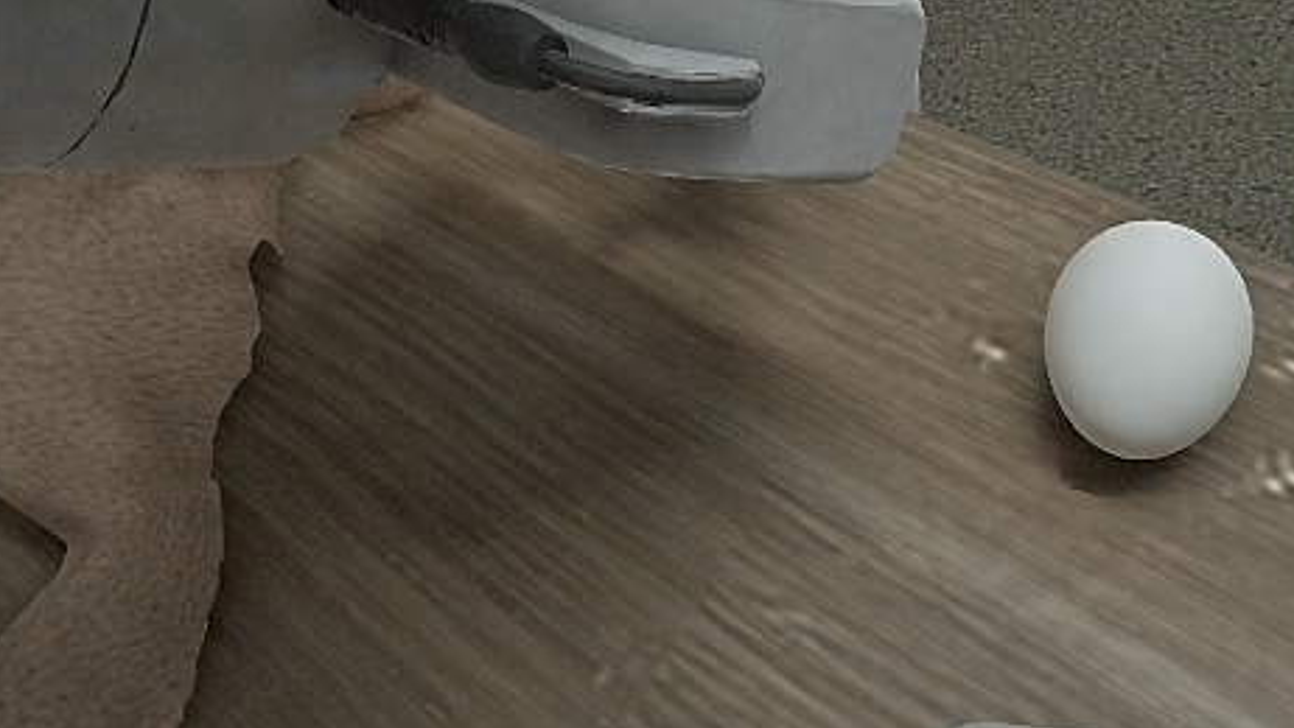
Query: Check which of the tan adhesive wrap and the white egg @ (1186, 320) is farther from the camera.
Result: The tan adhesive wrap
